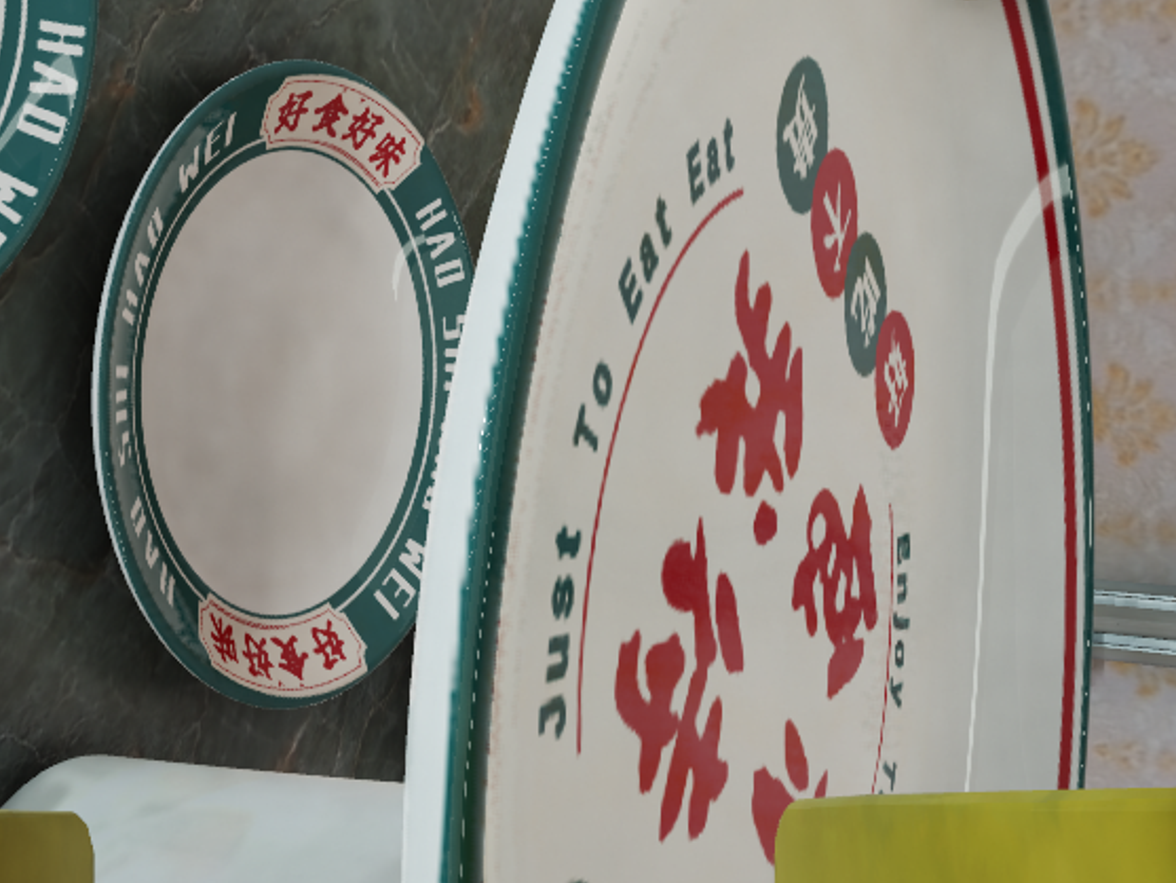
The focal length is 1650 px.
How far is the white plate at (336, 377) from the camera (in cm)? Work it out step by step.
Actual span ~ 17.5 cm
Edges: (220, 692), (325, 63)
Apparent span = sqrt((325 - 220)**2 + (692 - 63)**2) = 638 px
Distance from the camera = focal length * actual span / apparent span = 1650 * 17.5 / 638 = 45.3 cm
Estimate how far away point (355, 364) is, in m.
0.508
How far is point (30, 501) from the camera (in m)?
0.403
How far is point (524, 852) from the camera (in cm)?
11.6
